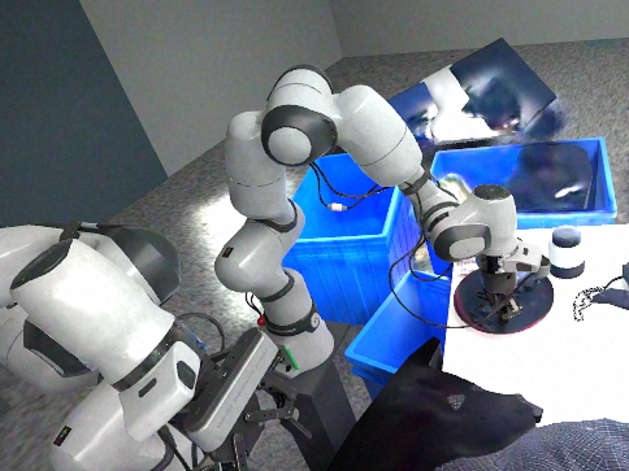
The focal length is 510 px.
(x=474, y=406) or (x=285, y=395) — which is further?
(x=474, y=406)

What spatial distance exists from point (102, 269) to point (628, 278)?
1121mm

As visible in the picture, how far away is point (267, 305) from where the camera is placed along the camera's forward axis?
1138 mm

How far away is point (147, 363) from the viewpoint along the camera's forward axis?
48.9 cm

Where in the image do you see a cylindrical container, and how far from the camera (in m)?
(564, 269), 1.220 m

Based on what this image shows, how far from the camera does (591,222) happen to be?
1.775 meters

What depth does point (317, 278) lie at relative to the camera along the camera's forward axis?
2228mm

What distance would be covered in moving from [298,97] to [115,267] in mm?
433

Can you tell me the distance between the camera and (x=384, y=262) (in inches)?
81.25

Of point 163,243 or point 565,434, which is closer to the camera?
point 163,243

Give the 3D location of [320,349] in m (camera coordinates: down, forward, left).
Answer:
(0.272, 1.221, -0.015)

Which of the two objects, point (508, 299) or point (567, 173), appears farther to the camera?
point (567, 173)

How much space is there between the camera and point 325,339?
1.237 m

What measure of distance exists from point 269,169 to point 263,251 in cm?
18.7

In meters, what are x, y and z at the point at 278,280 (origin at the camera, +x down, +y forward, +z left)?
(0.095, 1.077, 0.074)

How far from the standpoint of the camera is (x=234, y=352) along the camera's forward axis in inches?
20.05

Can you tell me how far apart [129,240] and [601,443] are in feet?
2.359

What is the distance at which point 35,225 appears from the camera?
2.288 feet
